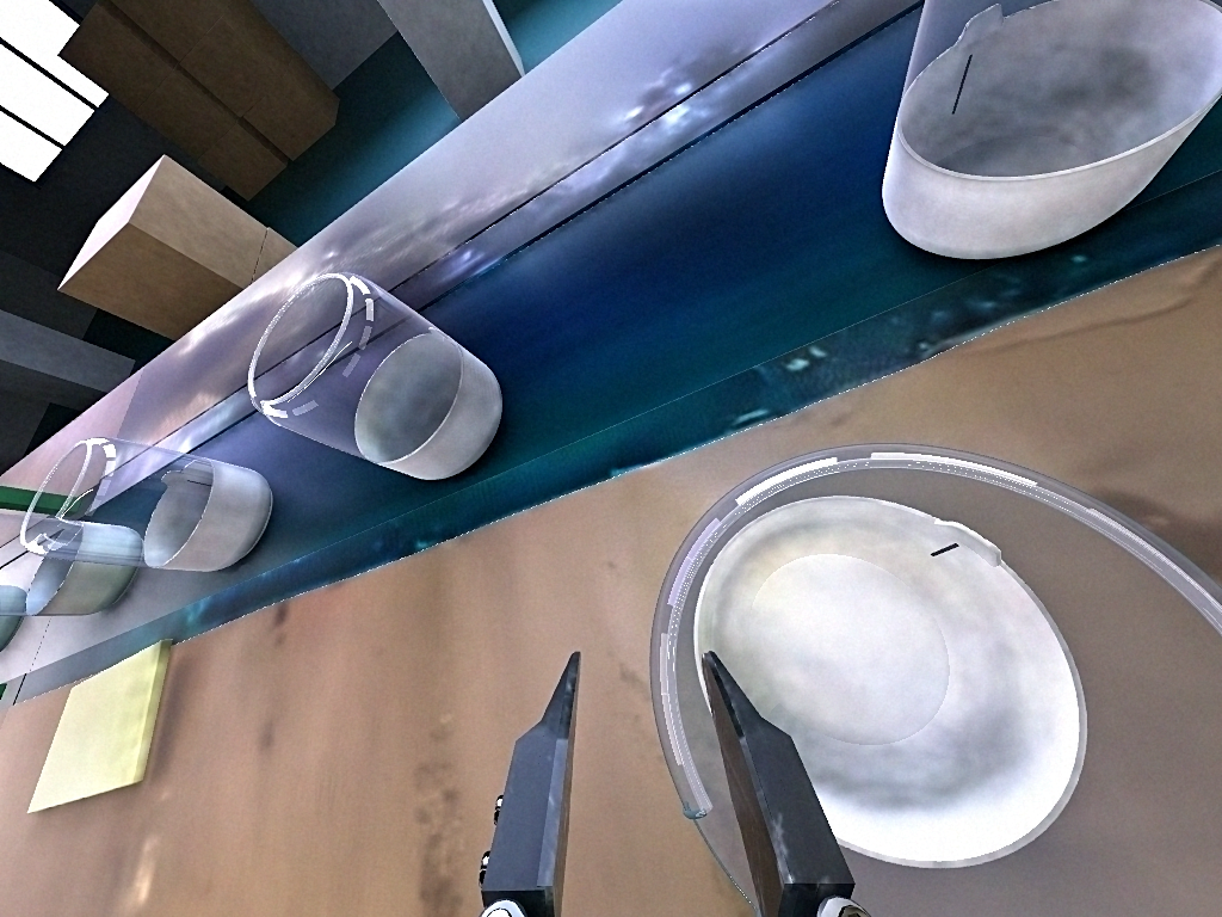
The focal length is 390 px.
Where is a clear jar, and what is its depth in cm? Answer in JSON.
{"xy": [209, 511], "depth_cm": 54.8}
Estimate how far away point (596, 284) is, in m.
0.50
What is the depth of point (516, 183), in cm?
64.1
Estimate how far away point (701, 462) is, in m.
0.35
